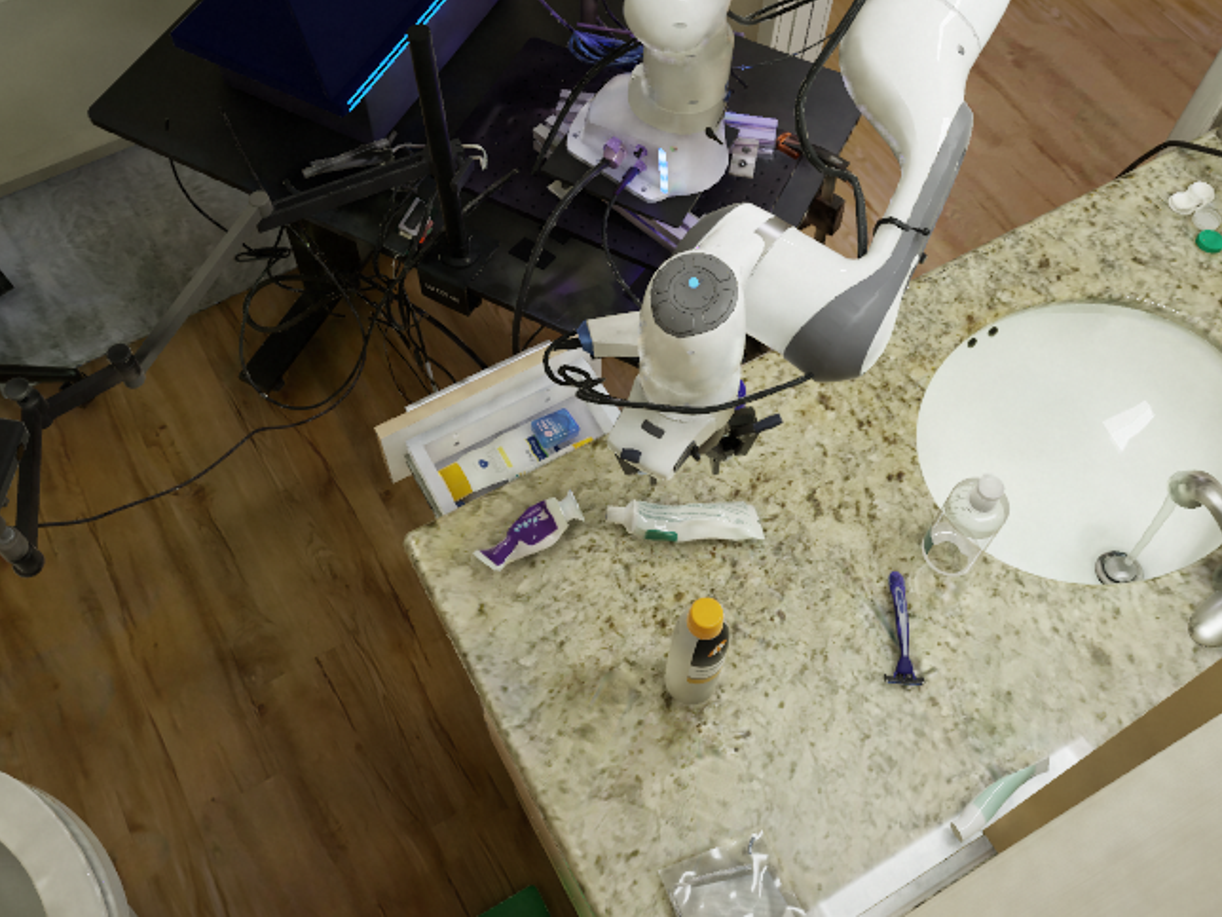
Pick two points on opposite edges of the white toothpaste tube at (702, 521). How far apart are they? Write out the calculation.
True span: about 14.7 cm
Opposite edges: (624, 520), (760, 522)
Span in pixels = sqrt((760 - 624)^2 + (522 - 520)^2) = 136 px
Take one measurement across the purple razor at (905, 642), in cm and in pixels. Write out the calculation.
True span: about 11.0 cm
Opposite edges: (905, 579), (905, 683)
Span in pixels = 683 - 579 = 104 px
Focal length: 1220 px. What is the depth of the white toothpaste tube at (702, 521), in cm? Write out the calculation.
Distance = focal length * true span / span in pixels = 1220 * 14.7 / 136 = 131.9 cm
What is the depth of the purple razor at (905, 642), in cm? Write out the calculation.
Distance = focal length * true span / span in pixels = 1220 * 11.0 / 104 = 129.0 cm
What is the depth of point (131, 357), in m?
1.31
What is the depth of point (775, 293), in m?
0.98
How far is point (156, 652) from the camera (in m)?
2.11
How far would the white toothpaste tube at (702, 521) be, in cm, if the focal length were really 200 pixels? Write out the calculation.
Distance = focal length * true span / span in pixels = 200 * 14.7 / 136 = 21.6 cm
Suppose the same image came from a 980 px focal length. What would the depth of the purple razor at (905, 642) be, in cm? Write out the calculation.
Distance = focal length * true span / span in pixels = 980 * 11.0 / 104 = 103.7 cm
